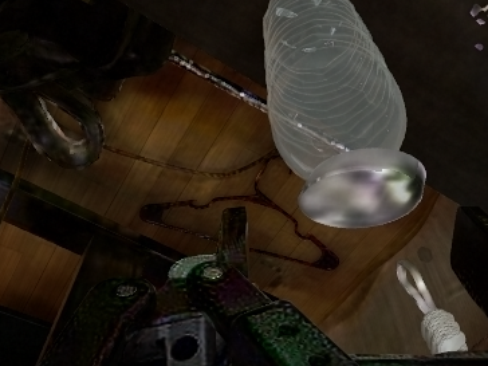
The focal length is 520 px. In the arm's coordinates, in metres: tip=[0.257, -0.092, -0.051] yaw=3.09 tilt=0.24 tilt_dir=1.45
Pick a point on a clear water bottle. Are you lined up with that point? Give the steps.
Clear water bottle: pixel (343, 77)
Going straight down, the gripper lands at: (340, 200)
Error right in the picture ≈ 0.006 m
Error up in the picture ≈ 0.027 m
Picture right, in the arm's axes = (cos(yaw), sin(yaw)) = (cos(3.09), sin(3.09)) = (-0.999, 0.052)
Picture up, in the arm's axes = (-sin(yaw), cos(yaw)) = (-0.052, -0.999)
Move = error right * picture right + error up * picture up = 0.006 * (-0.999, 0.052) + 0.027 * (-0.052, -0.999) = (-0.007, -0.027) m
Goal = tip + move = (0.257, -0.092) + (-0.007, -0.027) = (0.250, -0.119) m
Distance to move = sqrt((-0.007)^2 + (-0.027)^2) = 0.028 m
Lined up (within 0.02 m)? 0.028 >= 0.02, so no
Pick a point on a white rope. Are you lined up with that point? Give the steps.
White rope: pixel (436, 326)
Going straight down, the gripper lands at: (340, 200)
Error right in the picture ≈ 0.057 m
Error up in the picture ≈ -0.088 m
Picture right, in the arm's axes = (cos(yaw), sin(yaw)) = (cos(3.09), sin(3.09)) = (-0.999, 0.052)
Picture up, in the arm's axes = (-sin(yaw), cos(yaw)) = (-0.052, -0.999)
Move = error right * picture right + error up * picture up = 0.057 * (-0.999, 0.052) + (-0.088) * (-0.052, -0.999) = (-0.052, 0.091) m
Goal = tip + move = (0.257, -0.092) + (-0.052, 0.091) = (0.205, -0.001) m
Distance to move = sqrt((-0.052)^2 + 0.091^2) = 0.105 m
Lined up (within 0.02 m)? 0.105 >= 0.02, so no
